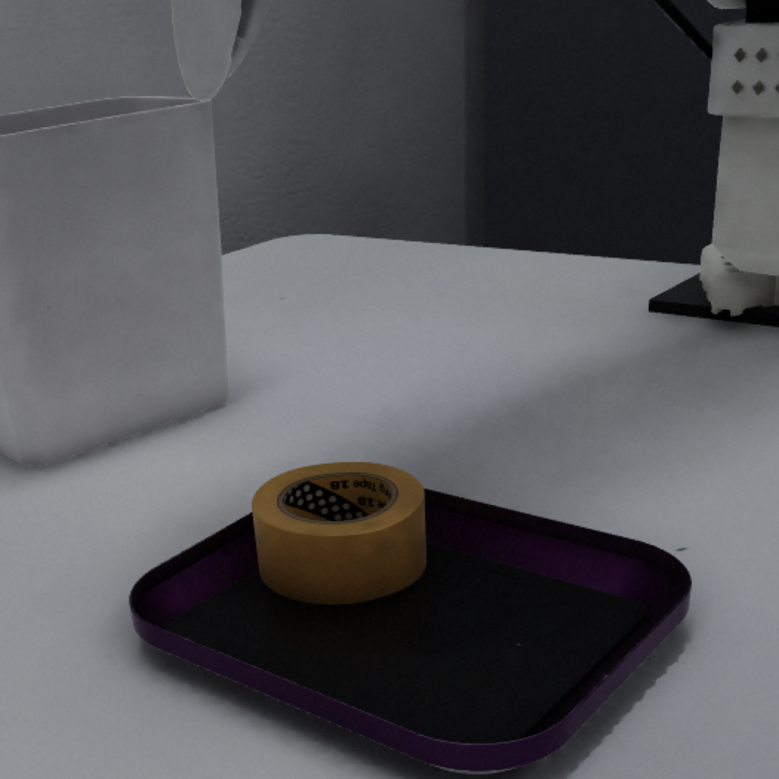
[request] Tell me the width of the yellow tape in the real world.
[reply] I'd put it at 40 millimeters.
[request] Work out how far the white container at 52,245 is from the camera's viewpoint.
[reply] 334 millimeters or so.
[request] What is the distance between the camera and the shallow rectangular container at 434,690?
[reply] About 223 millimeters from the camera.
